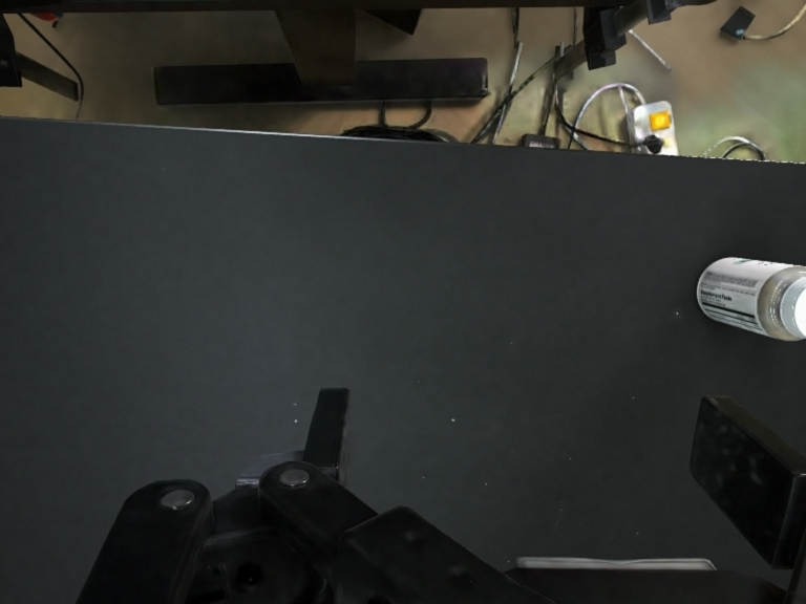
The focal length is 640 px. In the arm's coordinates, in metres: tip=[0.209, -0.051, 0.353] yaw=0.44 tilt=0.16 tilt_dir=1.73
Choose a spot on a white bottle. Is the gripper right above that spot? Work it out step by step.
White bottle: at (738, 296)
Going straight down, the gripper lands at: (410, 279)
Gap right in the image ~ 0.221 m
Gap up in the image ~ -0.001 m
Image right, in the arm's axes = (cos(yaw), sin(yaw)) = (cos(0.44), sin(0.44)) = (0.905, 0.426)
Image up, in the arm's axes = (-sin(yaw), cos(yaw)) = (-0.426, 0.905)
Move = gap right * image right + gap up * image up = 0.221 * (0.905, 0.426) + (-0.001) * (-0.426, 0.905) = (0.200, 0.093) m
Target = tip + move = (0.209, -0.051) + (0.200, 0.093) = (0.409, 0.042) m
Distance to move = sqrt(0.200**2 + 0.093**2) = 0.221 m
Lined up (within 0.02 m)? 0.221 >= 0.02, so no
